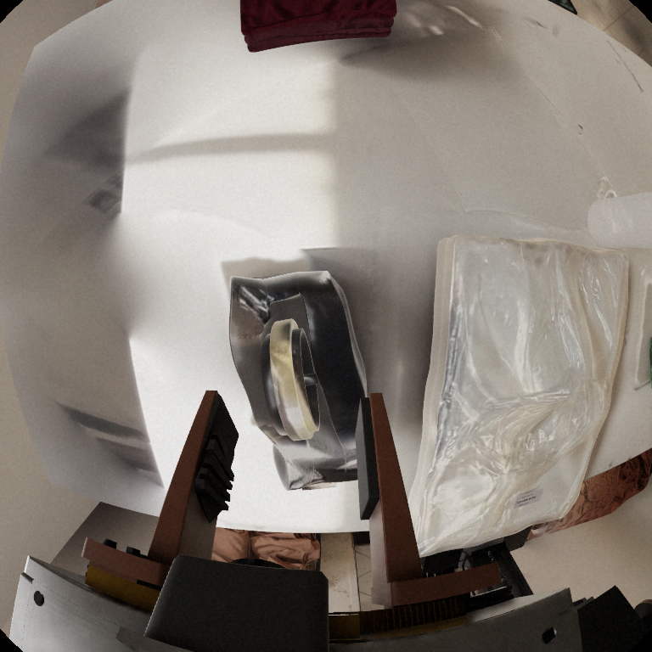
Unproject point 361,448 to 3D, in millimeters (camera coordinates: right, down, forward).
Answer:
(11, 40, 94)

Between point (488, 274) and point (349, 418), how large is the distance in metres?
0.163

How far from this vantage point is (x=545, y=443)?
258 mm

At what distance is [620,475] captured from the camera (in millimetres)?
891

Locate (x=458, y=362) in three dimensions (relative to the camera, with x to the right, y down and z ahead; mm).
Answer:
(111, 31, 240)

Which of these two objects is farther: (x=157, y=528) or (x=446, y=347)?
(x=446, y=347)

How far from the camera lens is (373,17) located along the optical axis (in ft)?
0.596

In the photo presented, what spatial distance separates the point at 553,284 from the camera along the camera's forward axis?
22.8 cm

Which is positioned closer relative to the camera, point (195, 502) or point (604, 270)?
point (195, 502)

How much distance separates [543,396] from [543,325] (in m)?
0.067

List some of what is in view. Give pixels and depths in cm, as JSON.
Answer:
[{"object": "office supply", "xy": [291, 399], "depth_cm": 17.3}]

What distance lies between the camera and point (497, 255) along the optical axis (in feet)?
0.740

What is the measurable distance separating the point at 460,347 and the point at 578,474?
29.1 centimetres

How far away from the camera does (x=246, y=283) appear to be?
0.204 m

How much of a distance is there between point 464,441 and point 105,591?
0.285m

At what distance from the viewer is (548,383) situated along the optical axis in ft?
0.765

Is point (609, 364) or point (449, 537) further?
point (449, 537)

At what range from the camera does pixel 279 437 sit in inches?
9.34
